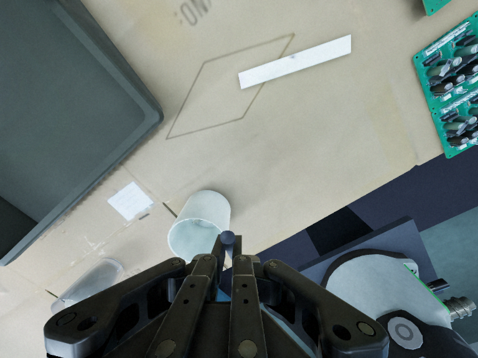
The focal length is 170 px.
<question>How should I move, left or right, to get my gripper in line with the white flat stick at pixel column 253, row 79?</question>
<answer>Right</answer>
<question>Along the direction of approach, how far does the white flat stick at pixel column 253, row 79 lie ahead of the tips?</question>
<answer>4.1 inches</answer>
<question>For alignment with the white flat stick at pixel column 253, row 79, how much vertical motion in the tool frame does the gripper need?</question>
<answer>Up: 7.4 inches</answer>
